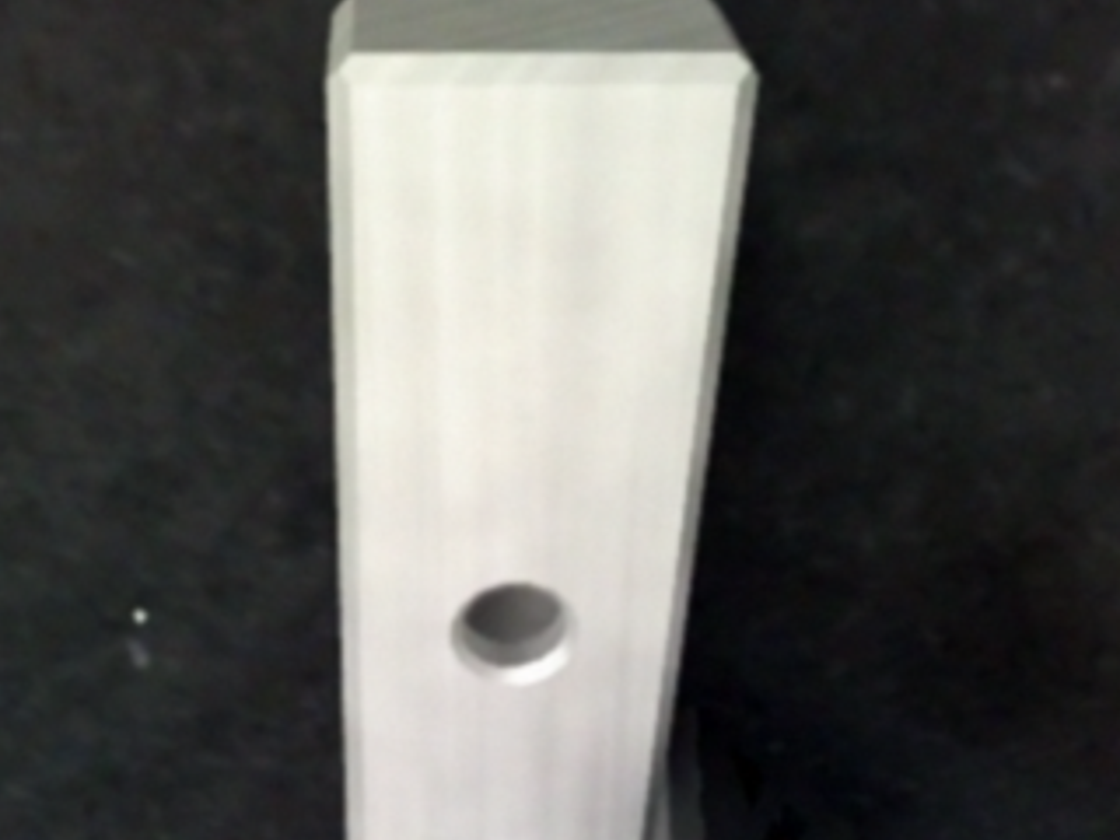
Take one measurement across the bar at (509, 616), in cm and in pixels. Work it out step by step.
Real span: about 1.8 cm
Endpoints: (343, 616), (686, 616)
Span in pixels = 686 - 343 = 343 px
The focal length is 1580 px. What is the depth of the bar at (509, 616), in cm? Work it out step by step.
Distance = focal length * real span / span in pixels = 1580 * 1.8 / 343 = 8.3 cm
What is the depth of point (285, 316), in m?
0.111
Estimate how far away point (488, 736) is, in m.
0.087
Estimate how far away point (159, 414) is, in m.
0.116
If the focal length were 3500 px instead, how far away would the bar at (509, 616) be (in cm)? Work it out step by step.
Distance = focal length * real span / span in pixels = 3500 * 1.8 / 343 = 18.4 cm
